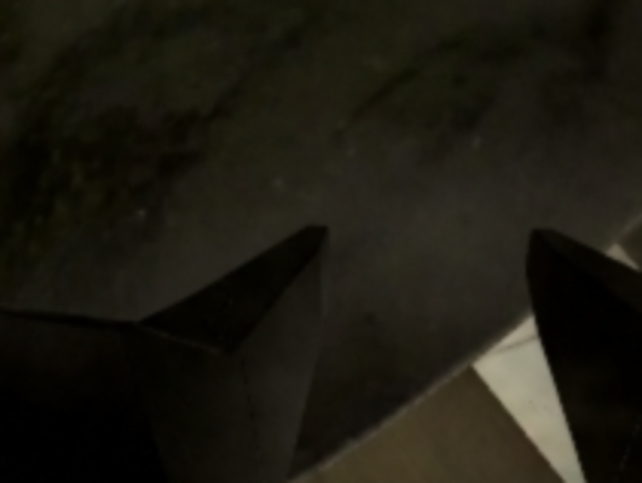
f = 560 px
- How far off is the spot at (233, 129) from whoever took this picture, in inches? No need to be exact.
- It's about 8in away.
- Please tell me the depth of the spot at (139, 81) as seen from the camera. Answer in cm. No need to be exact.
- It's 20cm away.
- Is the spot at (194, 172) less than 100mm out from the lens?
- No.
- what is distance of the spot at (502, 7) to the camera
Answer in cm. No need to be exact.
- 20cm.
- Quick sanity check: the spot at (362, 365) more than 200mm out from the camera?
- No.
